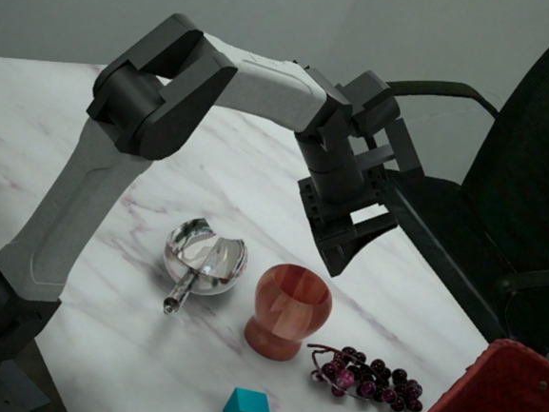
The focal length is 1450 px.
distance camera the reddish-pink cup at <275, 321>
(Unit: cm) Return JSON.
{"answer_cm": 176}

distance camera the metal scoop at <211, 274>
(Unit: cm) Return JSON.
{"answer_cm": 188}

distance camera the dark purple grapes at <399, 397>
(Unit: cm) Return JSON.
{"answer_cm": 181}

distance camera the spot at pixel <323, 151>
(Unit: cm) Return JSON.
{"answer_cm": 165}

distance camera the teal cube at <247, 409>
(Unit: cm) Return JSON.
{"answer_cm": 164}

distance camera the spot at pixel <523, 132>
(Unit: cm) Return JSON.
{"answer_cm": 270}

